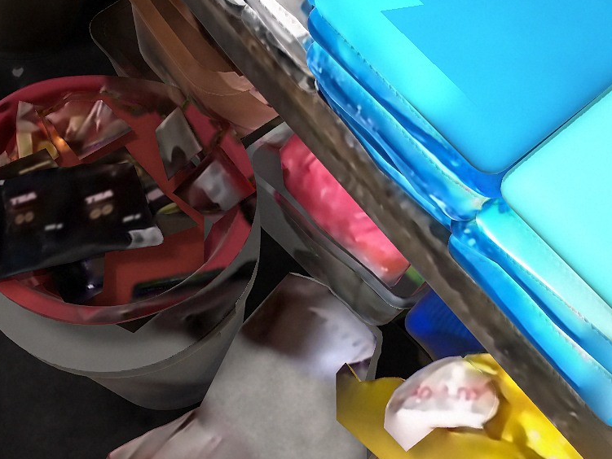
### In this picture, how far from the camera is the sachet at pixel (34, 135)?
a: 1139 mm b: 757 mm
b

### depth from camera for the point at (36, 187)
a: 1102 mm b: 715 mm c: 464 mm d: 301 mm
b

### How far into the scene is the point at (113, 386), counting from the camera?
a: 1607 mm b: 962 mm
b

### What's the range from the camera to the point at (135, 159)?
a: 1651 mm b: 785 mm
b

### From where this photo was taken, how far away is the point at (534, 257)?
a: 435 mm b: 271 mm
a

